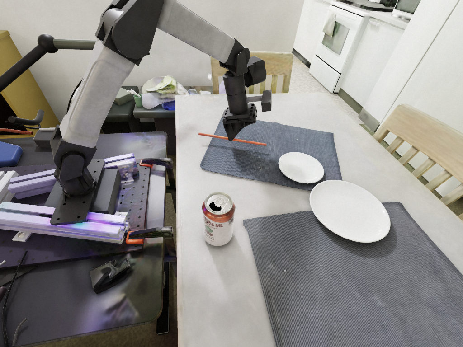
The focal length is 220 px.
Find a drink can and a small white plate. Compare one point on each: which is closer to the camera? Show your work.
Drink can: pixel (220, 203), depth: about 42.2 cm
Small white plate: pixel (288, 164), depth: about 68.7 cm
Compare the depths: 42.2 < 68.7
Closer: drink can
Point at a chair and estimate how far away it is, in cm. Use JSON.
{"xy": [408, 126], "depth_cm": 77.9}
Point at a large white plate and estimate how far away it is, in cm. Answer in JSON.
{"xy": [366, 226], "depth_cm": 53.9}
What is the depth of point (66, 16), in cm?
137.1
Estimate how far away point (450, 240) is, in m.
0.541
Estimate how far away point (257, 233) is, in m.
0.513
